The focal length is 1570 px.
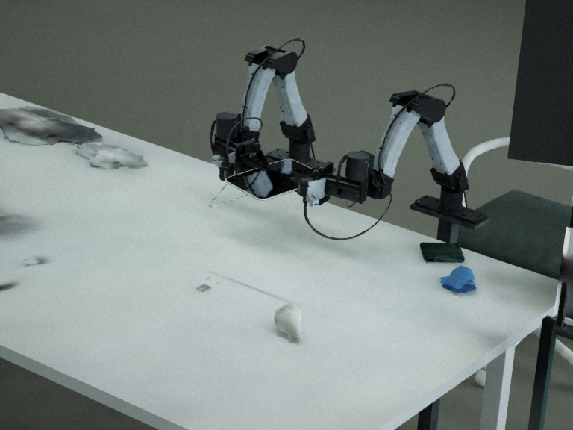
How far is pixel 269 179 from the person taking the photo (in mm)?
4110

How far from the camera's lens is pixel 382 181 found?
4.020 m

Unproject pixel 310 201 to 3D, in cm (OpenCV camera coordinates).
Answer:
(6.1, -3.3, 395.7)

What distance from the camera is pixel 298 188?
13.029ft

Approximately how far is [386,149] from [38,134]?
4.028 feet

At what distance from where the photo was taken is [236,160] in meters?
4.211

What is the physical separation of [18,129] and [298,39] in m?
0.967

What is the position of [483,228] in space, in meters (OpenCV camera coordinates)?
(0.625, 0.042, 4.995)

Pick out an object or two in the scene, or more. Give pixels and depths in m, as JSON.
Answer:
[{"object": "thin rectangular slab", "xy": [274, 179], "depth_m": 4.111}, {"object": "white light bulb", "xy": [285, 322], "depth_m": 3.632}, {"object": "blue cloth", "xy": [464, 275], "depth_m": 3.949}]

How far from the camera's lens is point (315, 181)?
3966 mm

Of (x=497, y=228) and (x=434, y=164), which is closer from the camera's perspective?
(x=434, y=164)

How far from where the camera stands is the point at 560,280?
3507 mm

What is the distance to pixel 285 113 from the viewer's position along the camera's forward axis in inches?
176.93

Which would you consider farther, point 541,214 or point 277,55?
point 541,214

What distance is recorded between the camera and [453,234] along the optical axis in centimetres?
435.7

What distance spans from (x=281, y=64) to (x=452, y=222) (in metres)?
0.641

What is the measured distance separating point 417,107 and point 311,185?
34.0cm
